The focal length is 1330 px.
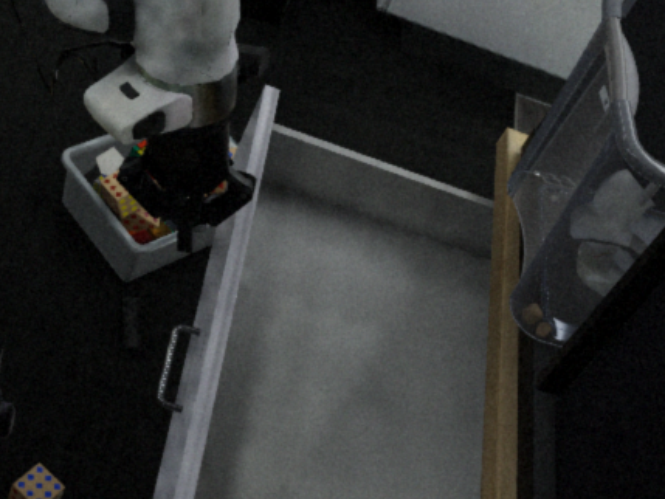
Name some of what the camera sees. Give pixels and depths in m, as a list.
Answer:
- patterned cube (33,488): 2.002 m

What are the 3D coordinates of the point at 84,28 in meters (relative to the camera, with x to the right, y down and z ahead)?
(-0.205, -0.183, 1.102)

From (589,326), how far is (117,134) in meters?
0.48

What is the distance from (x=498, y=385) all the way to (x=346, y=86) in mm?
1589

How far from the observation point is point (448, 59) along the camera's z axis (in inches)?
119.00

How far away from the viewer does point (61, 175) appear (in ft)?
8.06

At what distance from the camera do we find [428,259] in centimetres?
167.8

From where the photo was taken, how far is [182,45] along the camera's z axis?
107.6 centimetres

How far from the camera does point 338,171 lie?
1.63 m

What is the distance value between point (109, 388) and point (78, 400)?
0.06m

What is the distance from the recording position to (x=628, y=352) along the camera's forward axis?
1.21 metres

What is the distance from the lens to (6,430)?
2.523 ft

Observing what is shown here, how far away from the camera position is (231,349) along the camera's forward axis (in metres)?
1.49

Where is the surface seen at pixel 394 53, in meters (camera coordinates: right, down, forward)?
(0.141, -0.447, 3.016)

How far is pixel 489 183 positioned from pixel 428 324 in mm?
1291
